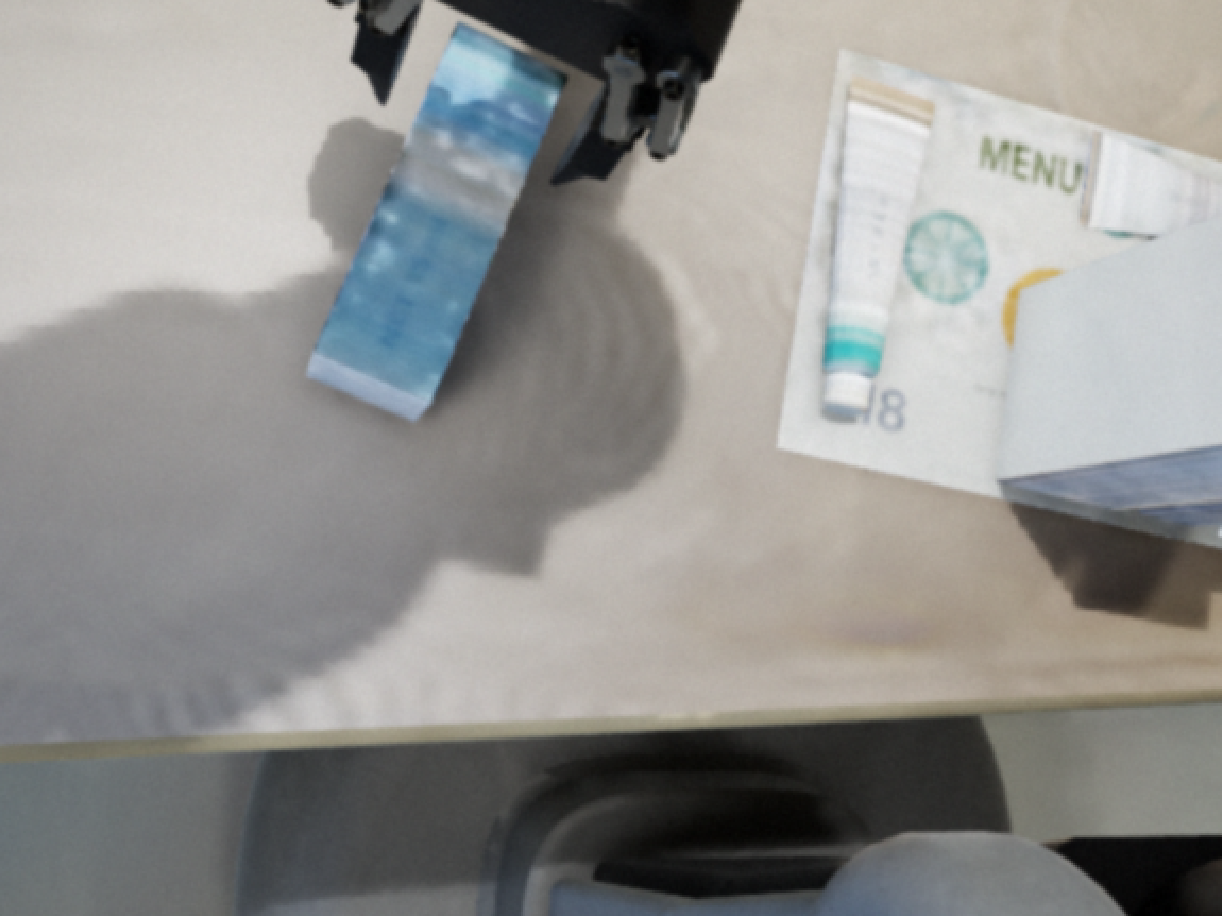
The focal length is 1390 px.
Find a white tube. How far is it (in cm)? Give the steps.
Position in the image: (887, 205)
Edges: (837, 223), (907, 231)
Apparent span = √((907 − 837)² + (231 − 223)²) = 70 px
Real span ≈ 2.7 cm
Distance from the camera = focal length × real span / apparent span = 1390 × 2.7 / 70 = 53.6 cm
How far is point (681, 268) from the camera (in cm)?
49.5
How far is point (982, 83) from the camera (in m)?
0.534
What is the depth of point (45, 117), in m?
0.447
